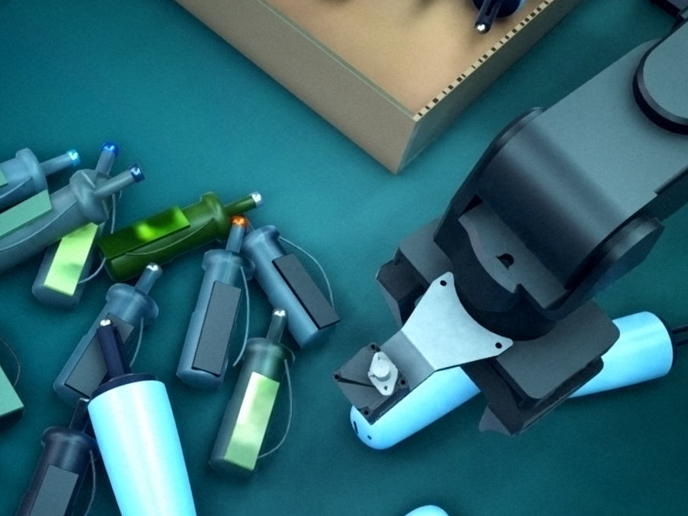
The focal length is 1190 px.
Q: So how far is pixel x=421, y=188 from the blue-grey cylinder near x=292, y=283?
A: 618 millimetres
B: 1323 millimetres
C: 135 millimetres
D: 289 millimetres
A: C
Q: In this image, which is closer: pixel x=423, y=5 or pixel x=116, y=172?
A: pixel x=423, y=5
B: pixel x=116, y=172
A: B
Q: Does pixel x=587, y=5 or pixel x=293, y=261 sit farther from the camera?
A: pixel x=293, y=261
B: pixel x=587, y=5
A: B
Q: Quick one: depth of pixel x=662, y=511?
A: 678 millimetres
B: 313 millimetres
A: A
